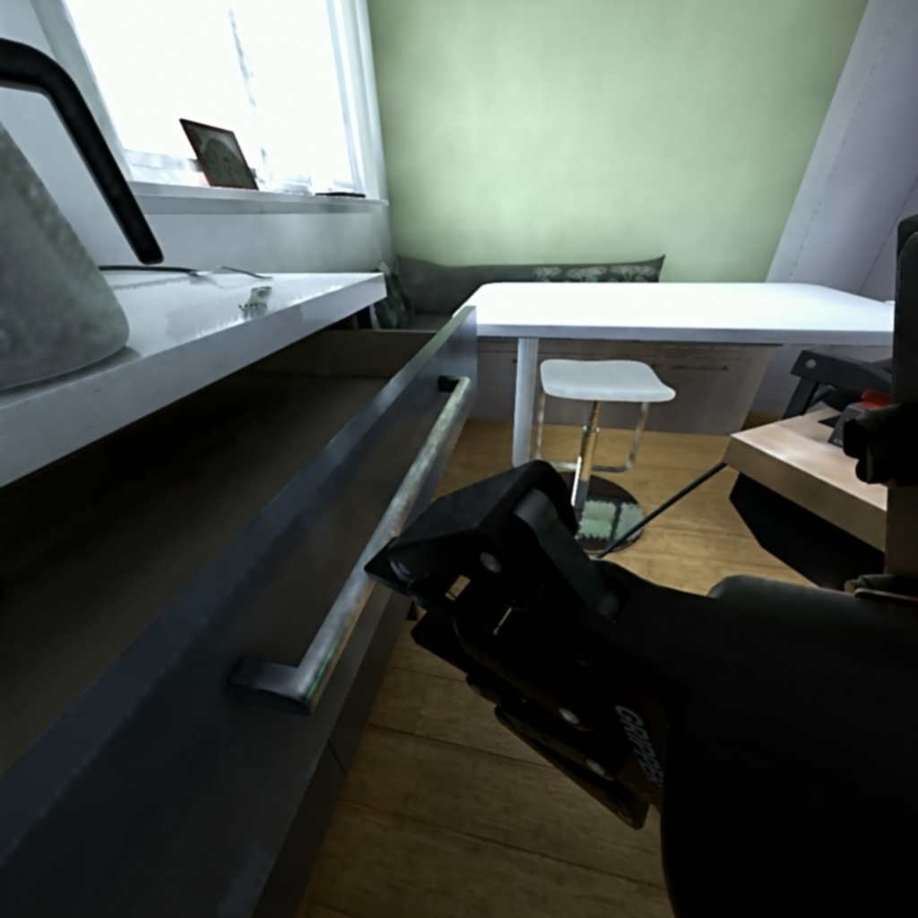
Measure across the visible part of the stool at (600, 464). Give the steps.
Actual size: about 67.2 cm
Edges: (593, 553), (609, 360)
Apparent size = sqrt((609 - 593)^2 + (553 - 360)^2) = 194 px
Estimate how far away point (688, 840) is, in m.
0.060
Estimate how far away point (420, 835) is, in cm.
72.3
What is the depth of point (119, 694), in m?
0.114
